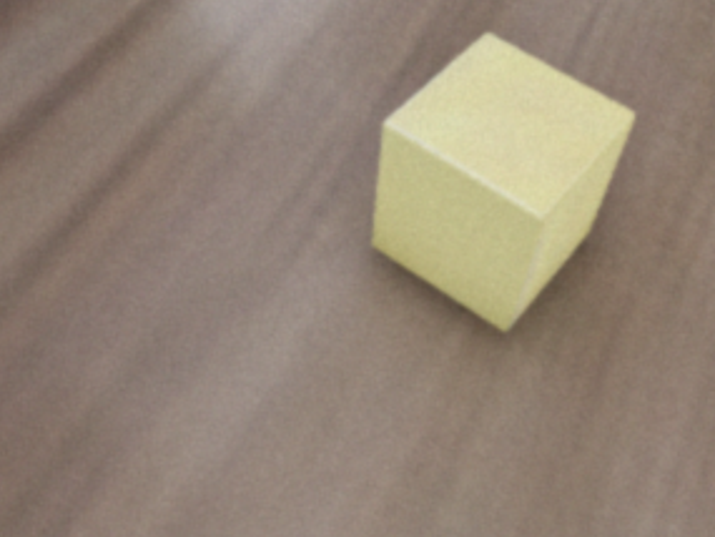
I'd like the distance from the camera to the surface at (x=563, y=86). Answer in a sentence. It's about 143 millimeters away.
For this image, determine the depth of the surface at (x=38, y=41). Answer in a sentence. It's 188 millimeters away.
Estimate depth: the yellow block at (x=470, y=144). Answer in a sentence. The camera is 134 millimeters from the yellow block at (x=470, y=144).
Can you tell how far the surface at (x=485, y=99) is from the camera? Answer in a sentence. Its depth is about 140 millimeters.
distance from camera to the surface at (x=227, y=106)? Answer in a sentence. It's 180 millimeters away.
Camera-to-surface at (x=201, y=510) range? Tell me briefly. Depth: 132 millimeters.
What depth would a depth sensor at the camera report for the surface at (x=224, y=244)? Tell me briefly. Estimated at 160 millimeters.
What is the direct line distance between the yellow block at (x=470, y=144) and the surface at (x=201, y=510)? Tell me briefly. Somewhere around 66 millimeters.
